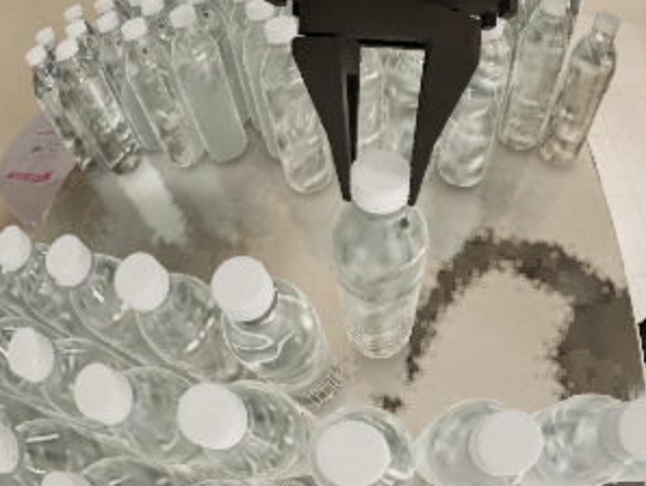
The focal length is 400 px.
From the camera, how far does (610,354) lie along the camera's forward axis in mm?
320

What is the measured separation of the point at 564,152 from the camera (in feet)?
1.39

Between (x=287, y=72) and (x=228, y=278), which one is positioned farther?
(x=287, y=72)

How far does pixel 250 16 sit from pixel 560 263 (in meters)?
0.42

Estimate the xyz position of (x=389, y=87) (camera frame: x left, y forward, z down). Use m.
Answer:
(-0.060, 0.354, -0.146)

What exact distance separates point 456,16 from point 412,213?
0.331 ft

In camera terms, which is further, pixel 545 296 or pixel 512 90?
pixel 512 90

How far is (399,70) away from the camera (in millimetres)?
329

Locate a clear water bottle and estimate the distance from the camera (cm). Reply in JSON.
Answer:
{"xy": [291, 341], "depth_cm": 21.0}

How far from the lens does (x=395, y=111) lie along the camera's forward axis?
1.215ft

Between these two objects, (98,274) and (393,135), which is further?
(393,135)

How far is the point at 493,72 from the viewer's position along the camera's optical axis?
313 millimetres

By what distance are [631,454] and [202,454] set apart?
0.767 ft

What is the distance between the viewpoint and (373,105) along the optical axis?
360 mm

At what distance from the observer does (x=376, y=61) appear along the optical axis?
331 millimetres

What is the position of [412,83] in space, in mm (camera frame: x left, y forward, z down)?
(-78, 331, -142)

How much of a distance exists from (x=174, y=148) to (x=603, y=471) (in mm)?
536

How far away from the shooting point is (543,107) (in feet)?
1.33
